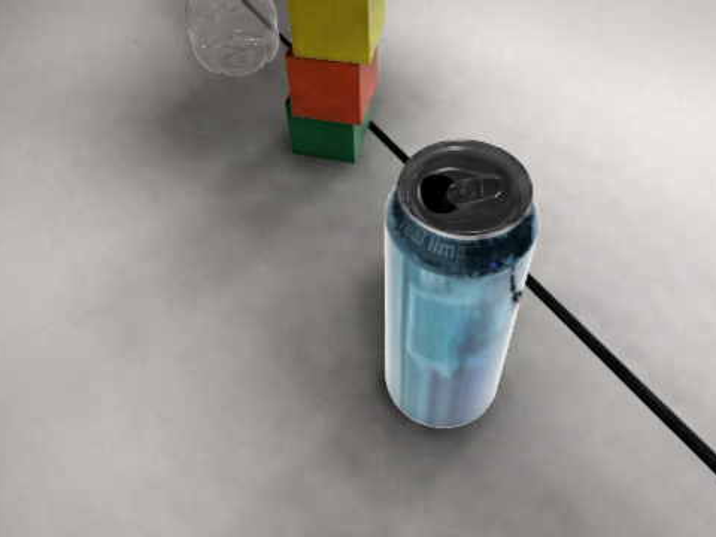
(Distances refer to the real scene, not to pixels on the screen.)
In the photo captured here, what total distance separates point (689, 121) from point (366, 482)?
0.39 metres

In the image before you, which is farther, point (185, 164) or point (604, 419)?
point (185, 164)

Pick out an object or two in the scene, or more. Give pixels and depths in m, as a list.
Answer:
- blue can (487, 217): 0.272 m
- red block (318, 84): 0.455 m

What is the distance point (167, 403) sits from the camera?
0.41 m

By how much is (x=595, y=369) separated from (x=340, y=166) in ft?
0.78

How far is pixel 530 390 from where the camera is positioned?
40.4 centimetres

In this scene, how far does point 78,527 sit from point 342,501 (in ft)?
0.45

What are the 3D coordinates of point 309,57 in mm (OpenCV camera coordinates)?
(-30, -134, 439)

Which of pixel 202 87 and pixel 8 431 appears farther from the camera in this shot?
pixel 202 87

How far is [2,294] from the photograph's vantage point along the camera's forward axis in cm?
46.1

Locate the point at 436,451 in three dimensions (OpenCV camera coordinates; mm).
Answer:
(44, 102, 384)

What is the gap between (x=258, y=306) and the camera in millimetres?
448

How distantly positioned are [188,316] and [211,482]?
112 mm

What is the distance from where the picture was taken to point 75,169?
1.740ft

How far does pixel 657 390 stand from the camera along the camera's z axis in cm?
40.1

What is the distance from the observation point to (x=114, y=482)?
381 mm

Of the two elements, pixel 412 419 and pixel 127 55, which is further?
pixel 127 55

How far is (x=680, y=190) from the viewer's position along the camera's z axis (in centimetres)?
49.7
